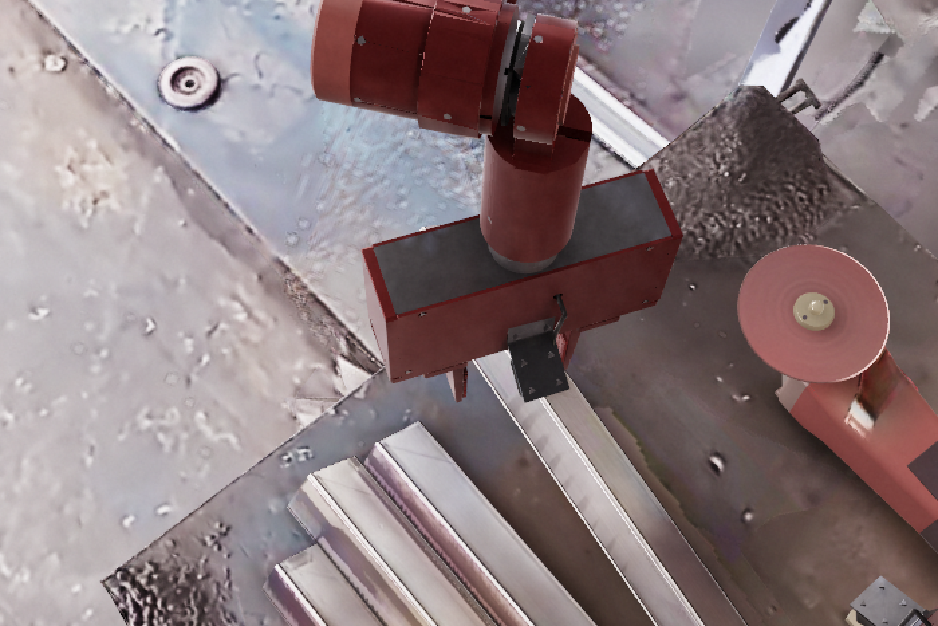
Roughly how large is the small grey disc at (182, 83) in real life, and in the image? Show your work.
Actual size ≈ 9.6 cm
Edges: (158, 83), (221, 83)
Size in pixels = 221 - 158 = 63 px
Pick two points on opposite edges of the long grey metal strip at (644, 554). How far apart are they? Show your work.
Actual size ≈ 5.5 cm
Edges: (619, 573), (680, 529)
Size in pixels = √((680 - 619)² + (573 - 529)²) = 75 px
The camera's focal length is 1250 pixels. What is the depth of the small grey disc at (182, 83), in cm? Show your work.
Distance from the camera = focal length × actual size / size in pixels = 1250 × 9.6 / 63 = 190.5 cm
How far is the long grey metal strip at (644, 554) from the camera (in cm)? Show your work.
Distance from the camera = focal length × actual size / size in pixels = 1250 × 5.5 / 75 = 91.7 cm
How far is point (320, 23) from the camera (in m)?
0.492
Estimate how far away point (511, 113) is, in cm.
51.5
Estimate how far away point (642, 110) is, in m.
1.947
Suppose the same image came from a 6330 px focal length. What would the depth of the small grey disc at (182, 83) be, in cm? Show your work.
Distance from the camera = focal length × actual size / size in pixels = 6330 × 9.6 / 63 = 964.6 cm
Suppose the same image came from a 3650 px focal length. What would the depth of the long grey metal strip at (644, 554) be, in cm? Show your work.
Distance from the camera = focal length × actual size / size in pixels = 3650 × 5.5 / 75 = 267.7 cm
